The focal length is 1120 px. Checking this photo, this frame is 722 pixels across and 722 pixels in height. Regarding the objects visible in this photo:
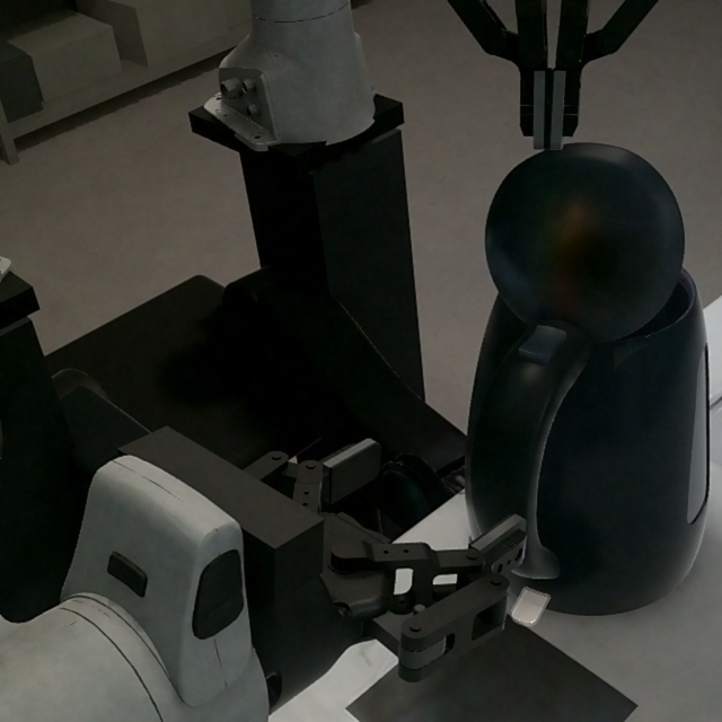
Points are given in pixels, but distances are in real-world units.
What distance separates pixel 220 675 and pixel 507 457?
23.5 centimetres

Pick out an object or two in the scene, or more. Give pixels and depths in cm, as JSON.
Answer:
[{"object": "kettle", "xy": [616, 527], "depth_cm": 66.8}]

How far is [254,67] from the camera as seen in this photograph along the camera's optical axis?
124.8cm

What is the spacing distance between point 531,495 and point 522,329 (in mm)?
104

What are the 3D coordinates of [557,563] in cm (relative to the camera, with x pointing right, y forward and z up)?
(12.1, 68.8, -12.5)

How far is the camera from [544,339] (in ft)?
2.002

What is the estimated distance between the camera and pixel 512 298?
2.103ft

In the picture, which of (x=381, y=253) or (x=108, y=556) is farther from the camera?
(x=381, y=253)

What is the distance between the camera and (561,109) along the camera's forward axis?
0.530 metres

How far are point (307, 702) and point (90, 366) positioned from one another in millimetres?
906

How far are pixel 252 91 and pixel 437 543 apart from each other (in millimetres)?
681

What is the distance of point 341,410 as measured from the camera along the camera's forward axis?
1.224 meters

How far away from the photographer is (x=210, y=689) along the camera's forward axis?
401 mm

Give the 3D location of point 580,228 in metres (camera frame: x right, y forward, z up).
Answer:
(0.119, 0.606, 0.072)

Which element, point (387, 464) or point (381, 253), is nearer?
point (387, 464)

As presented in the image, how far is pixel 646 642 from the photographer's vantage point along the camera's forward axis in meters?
0.698

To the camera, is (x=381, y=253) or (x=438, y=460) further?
(x=381, y=253)

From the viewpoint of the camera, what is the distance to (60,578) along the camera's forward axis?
123.0cm
